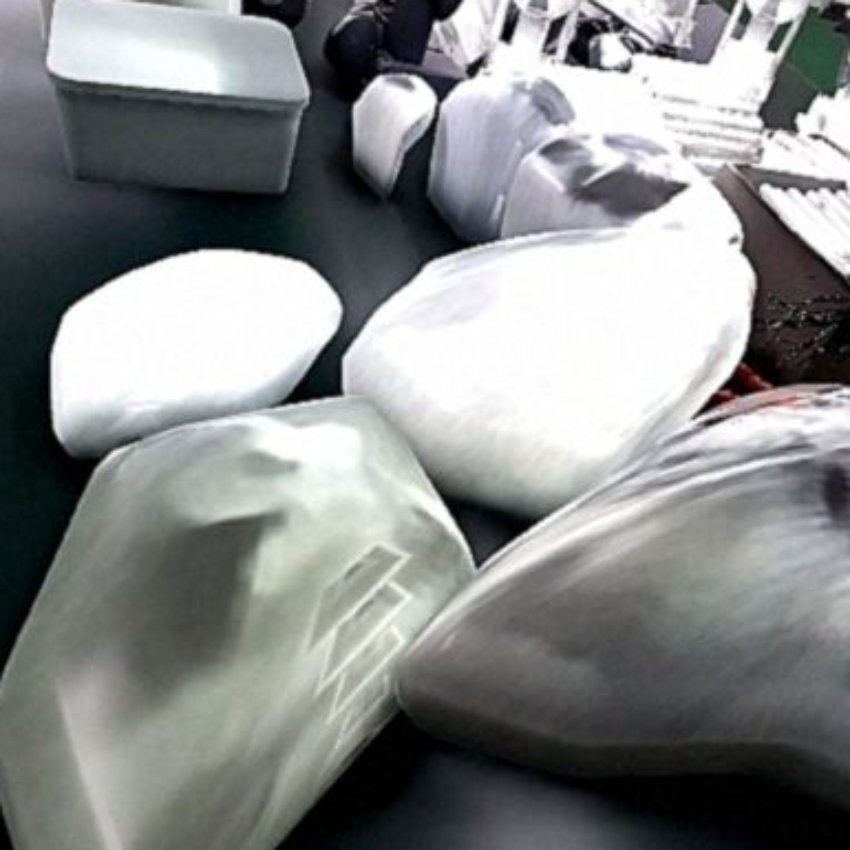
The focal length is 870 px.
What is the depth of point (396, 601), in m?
0.435
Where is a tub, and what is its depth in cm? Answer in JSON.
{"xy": [162, 126], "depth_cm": 71.2}
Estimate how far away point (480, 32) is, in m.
1.053
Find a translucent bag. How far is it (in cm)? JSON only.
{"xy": [177, 734], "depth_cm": 36.5}
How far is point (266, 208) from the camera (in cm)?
76.5
